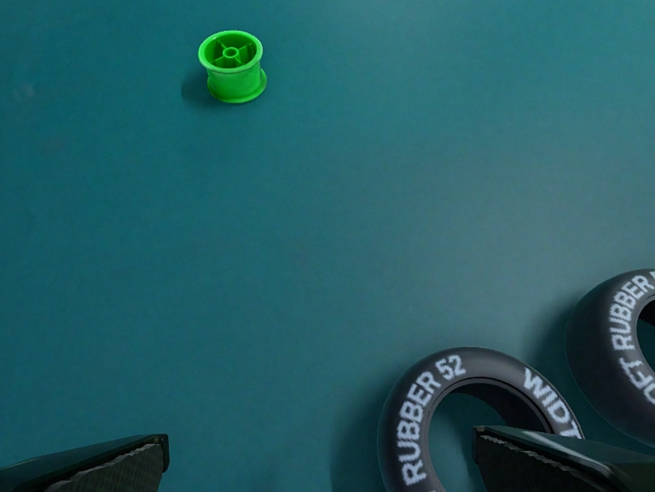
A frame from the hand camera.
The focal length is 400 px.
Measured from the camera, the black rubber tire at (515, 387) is 9.9 cm away.
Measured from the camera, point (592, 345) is 10.9 cm away.
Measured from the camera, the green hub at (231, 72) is 15.8 cm away.
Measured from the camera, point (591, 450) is 4.1 cm away.
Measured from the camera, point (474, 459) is 6.3 cm away.
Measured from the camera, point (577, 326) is 11.7 cm away.
